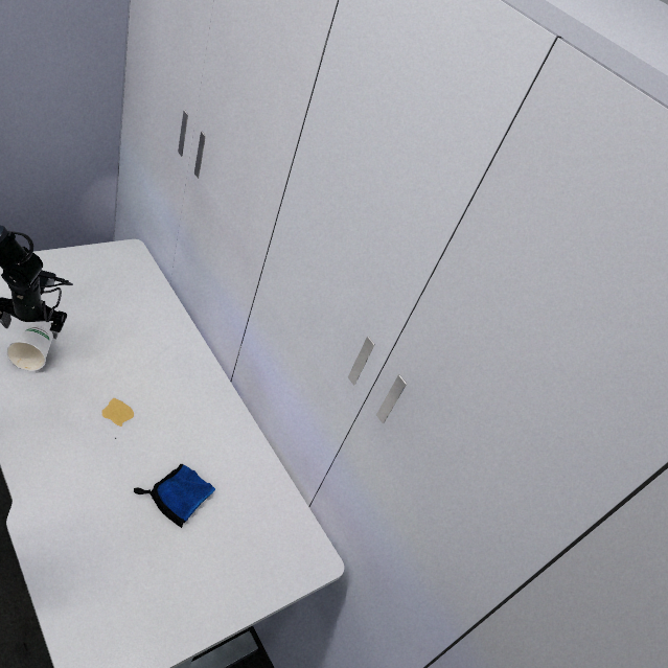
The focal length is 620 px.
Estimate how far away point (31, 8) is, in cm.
155.4
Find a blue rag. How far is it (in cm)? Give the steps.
Pixel: (175, 505)
Opposite edges: (158, 508), (191, 469)
Span in pixels = sqrt((191 - 158)^2 + (508 - 469)^2) = 51 px
True span ≈ 11.5 cm
Depth = focal length * true span / span in pixels = 620 * 11.5 / 51 = 139.8 cm
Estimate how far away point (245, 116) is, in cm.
133.8
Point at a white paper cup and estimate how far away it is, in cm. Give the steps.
Pixel: (32, 353)
Opposite edges: (21, 333), (45, 357)
Span in pixels = sqrt((45 - 21)^2 + (357 - 333)^2) = 34 px
True span ≈ 8.3 cm
Depth = focal length * true span / span in pixels = 620 * 8.3 / 34 = 151.4 cm
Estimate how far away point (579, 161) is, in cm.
75.4
